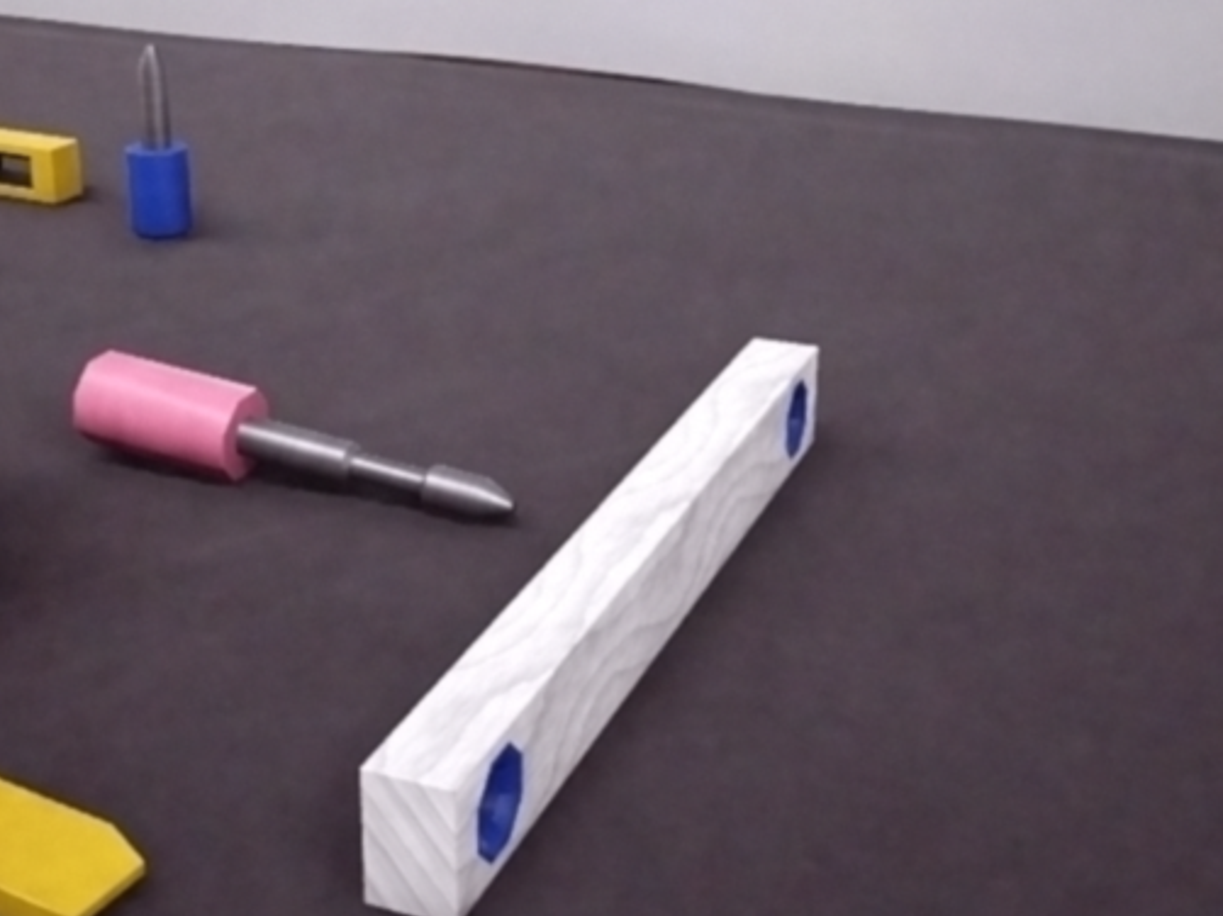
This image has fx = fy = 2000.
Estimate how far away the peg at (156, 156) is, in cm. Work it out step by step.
Physical size ~ 5.2 cm
Opposite edges: (149, 44), (162, 238)
Apparent size = sqrt((162 - 149)**2 + (238 - 44)**2) = 194 px
Depth = focal length * physical size / apparent size = 2000 * 5.2 / 194 = 53.6 cm
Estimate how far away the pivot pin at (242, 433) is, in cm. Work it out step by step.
Physical size ~ 9.0 cm
Opposite edges: (78, 389), (516, 509)
Apparent size = sqrt((516 - 78)**2 + (509 - 389)**2) = 454 px
Depth = focal length * physical size / apparent size = 2000 * 9.0 / 454 = 39.6 cm
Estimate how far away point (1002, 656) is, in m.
0.31
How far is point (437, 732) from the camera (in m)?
0.26
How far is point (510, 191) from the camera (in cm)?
58.0
